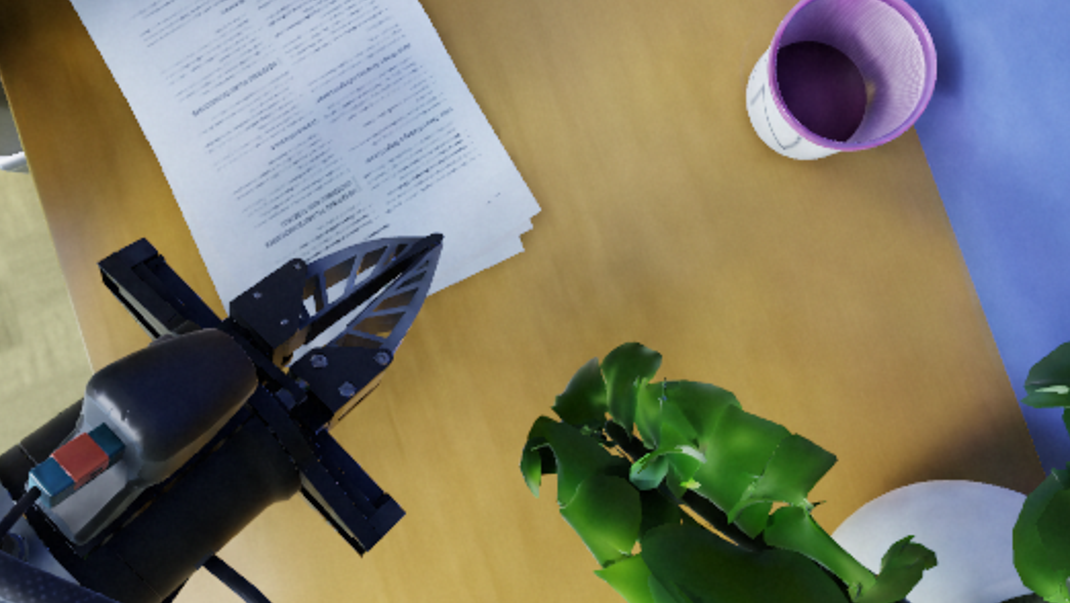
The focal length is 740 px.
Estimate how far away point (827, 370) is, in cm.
47.8
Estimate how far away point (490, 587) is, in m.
0.476
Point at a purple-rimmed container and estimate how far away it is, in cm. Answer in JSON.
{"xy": [866, 93], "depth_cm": 47.9}
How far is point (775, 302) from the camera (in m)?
0.481
